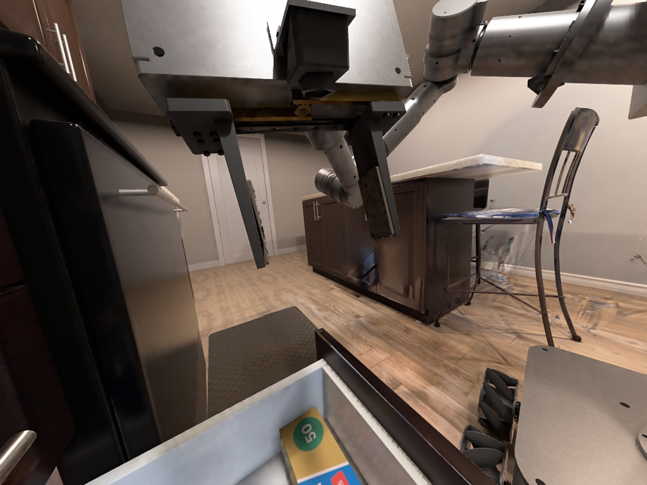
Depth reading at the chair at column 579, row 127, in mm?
The depth is 708mm.
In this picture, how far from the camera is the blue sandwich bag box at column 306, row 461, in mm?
Close to 256mm.
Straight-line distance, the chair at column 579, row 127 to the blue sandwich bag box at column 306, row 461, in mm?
About 1263mm, straight-line.
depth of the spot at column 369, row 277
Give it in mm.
The camera is 1527mm from the spot at column 369, row 277.
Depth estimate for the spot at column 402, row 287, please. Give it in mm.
Maybe 1274mm.
